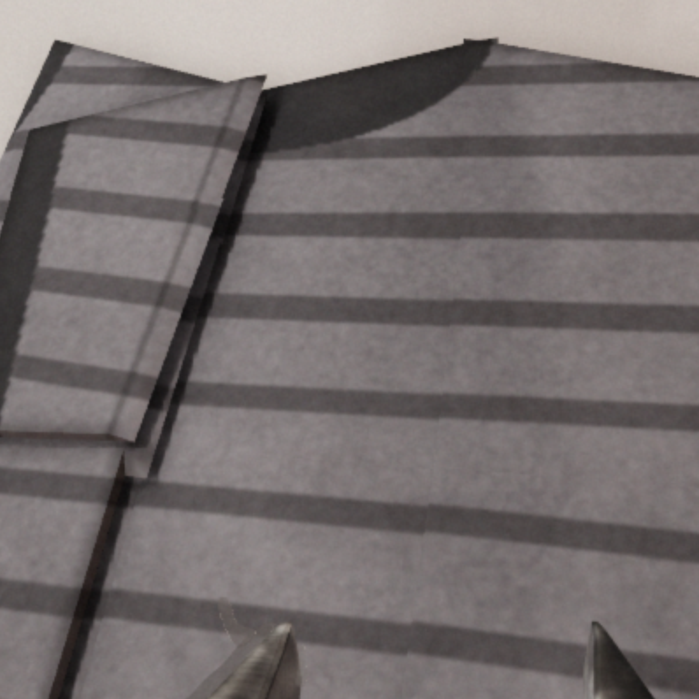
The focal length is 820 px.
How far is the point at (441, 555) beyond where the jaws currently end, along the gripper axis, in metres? 0.074 m
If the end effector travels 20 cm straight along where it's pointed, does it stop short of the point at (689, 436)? no
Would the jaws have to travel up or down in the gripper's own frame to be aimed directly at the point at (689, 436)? down
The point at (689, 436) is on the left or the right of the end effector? right
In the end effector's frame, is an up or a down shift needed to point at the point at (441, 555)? down
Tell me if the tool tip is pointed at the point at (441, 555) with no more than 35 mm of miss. no
